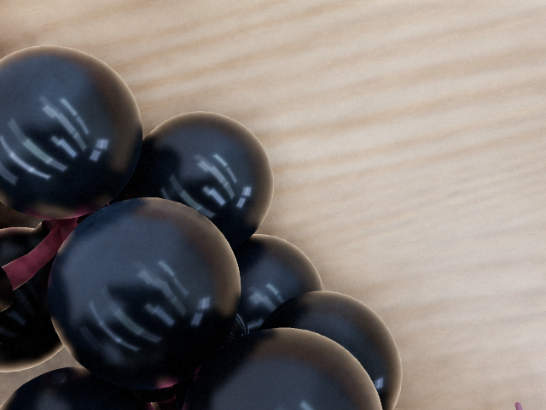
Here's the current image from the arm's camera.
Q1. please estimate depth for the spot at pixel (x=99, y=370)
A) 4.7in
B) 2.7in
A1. B

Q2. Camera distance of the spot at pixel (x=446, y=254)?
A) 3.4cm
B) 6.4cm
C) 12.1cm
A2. C

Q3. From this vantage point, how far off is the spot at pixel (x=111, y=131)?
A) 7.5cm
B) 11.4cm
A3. A

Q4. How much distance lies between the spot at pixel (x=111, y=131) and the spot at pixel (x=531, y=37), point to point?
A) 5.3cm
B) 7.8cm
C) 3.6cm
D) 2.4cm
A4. B

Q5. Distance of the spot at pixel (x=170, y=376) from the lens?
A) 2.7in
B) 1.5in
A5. A

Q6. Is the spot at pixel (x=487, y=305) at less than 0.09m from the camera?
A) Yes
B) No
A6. B

